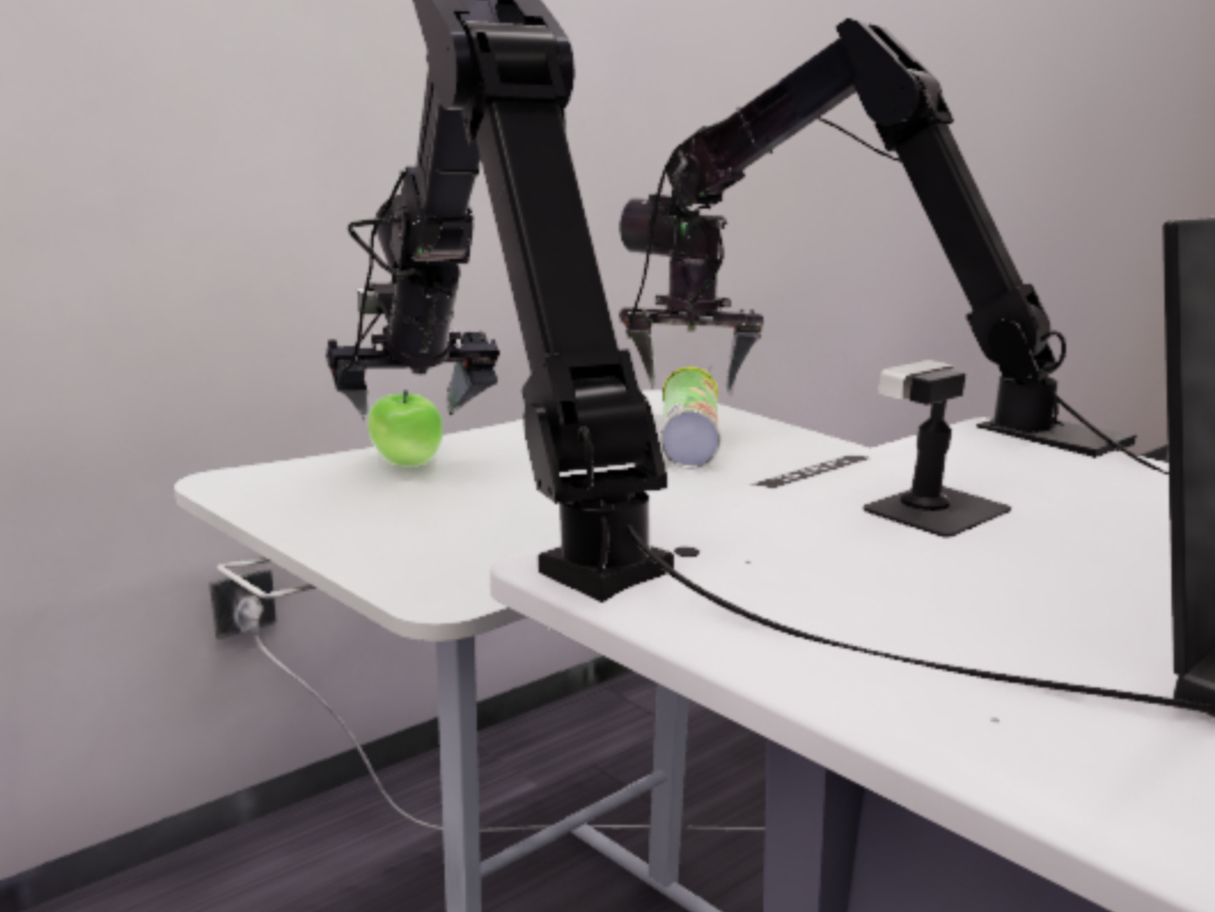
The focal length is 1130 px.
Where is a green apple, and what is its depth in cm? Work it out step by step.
Position in the image: (393, 422)
Edge pixels: (389, 394), (424, 463)
Size in the image = √((424 − 389)² + (463 − 394)²) = 77 px
True size ≈ 8.4 cm
Depth = focal length × true size ÷ size in the image = 1130 × 8.4 ÷ 77 = 123.3 cm
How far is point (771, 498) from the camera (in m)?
0.945
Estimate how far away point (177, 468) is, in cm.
147.2
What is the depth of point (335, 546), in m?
1.014
